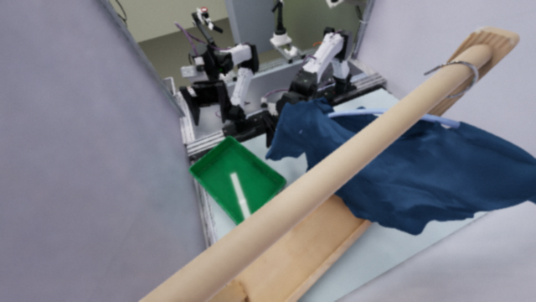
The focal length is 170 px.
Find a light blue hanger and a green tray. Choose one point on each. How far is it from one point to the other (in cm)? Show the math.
Light blue hanger: pixel (475, 80), depth ≈ 20.3 cm
Green tray: pixel (229, 163), depth ≈ 82.9 cm
Difference in the image plane ≈ 45.0 cm
Depth difference = 82.9 - 20.3 = 62.6 cm
Distance = √(difference in the image plane² + depth difference²) = √(45.0² + 62.6²) = 77.1 cm
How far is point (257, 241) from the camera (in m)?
0.121
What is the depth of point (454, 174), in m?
0.286
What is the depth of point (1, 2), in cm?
28.4
